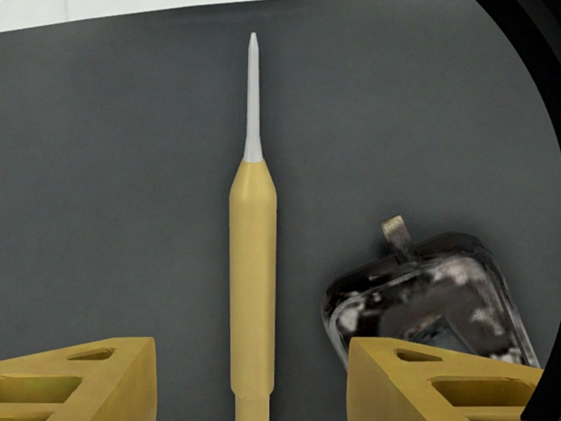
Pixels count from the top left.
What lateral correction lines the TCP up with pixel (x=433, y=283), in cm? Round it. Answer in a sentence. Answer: The left/right displacement of pixel (x=433, y=283) relative to the tool tip is 4 cm to the right.
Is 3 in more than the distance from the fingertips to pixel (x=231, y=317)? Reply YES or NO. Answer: YES
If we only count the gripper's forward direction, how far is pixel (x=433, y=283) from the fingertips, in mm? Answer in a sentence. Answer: Counting only the direction the gripper points, pixel (x=433, y=283) is ahead of the jaw tips by 39 mm.
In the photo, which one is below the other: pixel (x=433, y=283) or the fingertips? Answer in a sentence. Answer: The fingertips appear below pixel (x=433, y=283) in the photo.
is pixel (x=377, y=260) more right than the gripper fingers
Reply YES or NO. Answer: YES
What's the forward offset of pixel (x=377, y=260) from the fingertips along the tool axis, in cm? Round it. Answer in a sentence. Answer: Depth-wise, along the approach, pixel (x=377, y=260) lies in front of the fingers by 4 cm.
